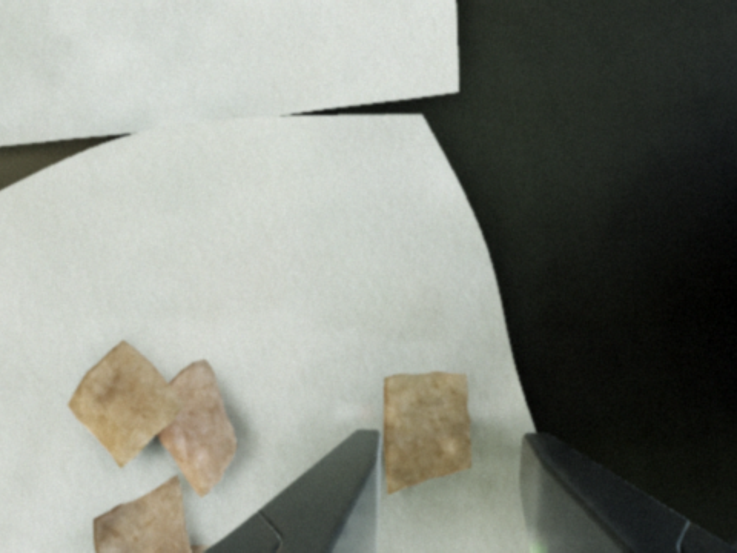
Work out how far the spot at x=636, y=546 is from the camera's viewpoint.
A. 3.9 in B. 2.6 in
B. 2.6 in
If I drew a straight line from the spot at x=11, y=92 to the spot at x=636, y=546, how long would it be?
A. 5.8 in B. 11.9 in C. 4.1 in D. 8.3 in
A. 5.8 in
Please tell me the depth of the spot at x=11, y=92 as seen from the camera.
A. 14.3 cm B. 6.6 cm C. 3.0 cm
A. 14.3 cm
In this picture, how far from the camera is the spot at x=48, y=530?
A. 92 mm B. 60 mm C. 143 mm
C. 143 mm
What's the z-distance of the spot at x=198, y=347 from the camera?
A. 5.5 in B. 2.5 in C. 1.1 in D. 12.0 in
A. 5.5 in
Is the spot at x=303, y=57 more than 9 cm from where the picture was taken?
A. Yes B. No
A. Yes
